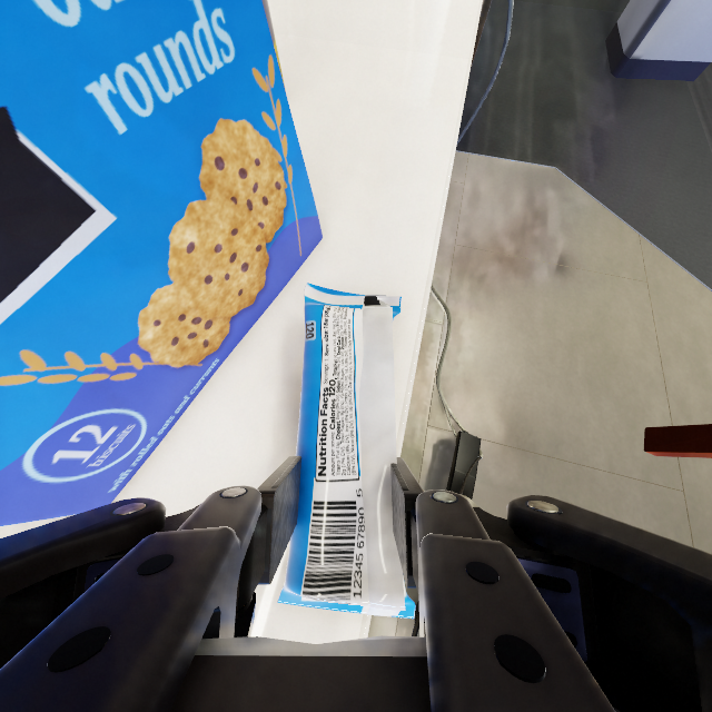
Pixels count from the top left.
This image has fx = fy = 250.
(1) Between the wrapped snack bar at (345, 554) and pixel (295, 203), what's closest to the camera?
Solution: It's the wrapped snack bar at (345, 554).
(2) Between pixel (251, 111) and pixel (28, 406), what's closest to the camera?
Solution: It's pixel (28, 406).
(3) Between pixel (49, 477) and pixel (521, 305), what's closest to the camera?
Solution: It's pixel (49, 477).
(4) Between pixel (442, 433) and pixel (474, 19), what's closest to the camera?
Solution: It's pixel (474, 19).
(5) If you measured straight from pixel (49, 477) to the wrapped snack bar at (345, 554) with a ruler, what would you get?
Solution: Approximately 11.3 cm.
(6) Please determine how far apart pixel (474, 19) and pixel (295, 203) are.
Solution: About 38.8 cm, straight-line.
